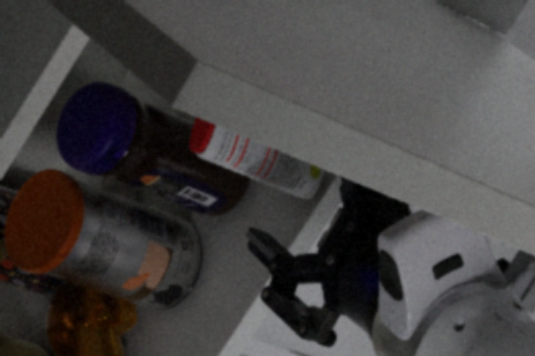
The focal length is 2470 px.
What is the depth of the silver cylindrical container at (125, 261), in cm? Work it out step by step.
True size ≈ 7.2 cm
Opposite edges: (113, 296), (146, 204)
Size in the image = √((146 - 113)² + (296 - 204)²) = 98 px
Distance = focal length × true size / size in the image = 2470 × 7.2 / 98 = 181.5 cm
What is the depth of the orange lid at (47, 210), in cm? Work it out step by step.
True size ≈ 7.6 cm
Opposite edges: (27, 271), (61, 170)
Size in the image = √((61 - 27)² + (271 - 170)²) = 107 px
Distance = focal length × true size / size in the image = 2470 × 7.6 / 107 = 175.4 cm
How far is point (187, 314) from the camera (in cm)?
184.7
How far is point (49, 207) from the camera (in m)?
1.775
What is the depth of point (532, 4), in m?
2.184
